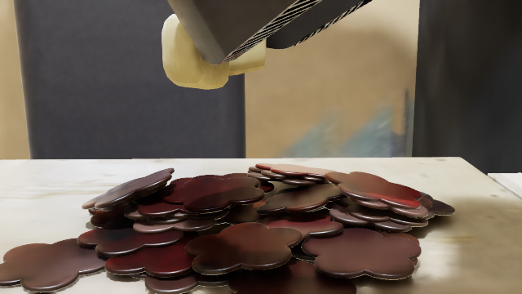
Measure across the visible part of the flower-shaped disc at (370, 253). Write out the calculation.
Actual size ~ 3.9 cm
Opposite edges: (304, 251), (420, 255)
Size in the image = sqrt((420 - 304)**2 + (255 - 251)**2) = 116 px
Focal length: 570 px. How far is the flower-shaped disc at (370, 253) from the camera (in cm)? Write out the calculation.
Distance = focal length * actual size / size in the image = 570 * 3.9 / 116 = 19.2 cm
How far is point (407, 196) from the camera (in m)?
0.23
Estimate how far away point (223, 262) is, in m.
0.18
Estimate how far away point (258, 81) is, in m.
0.92
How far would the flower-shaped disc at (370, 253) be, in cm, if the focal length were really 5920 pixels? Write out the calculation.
Distance = focal length * actual size / size in the image = 5920 * 3.9 / 116 = 199.0 cm
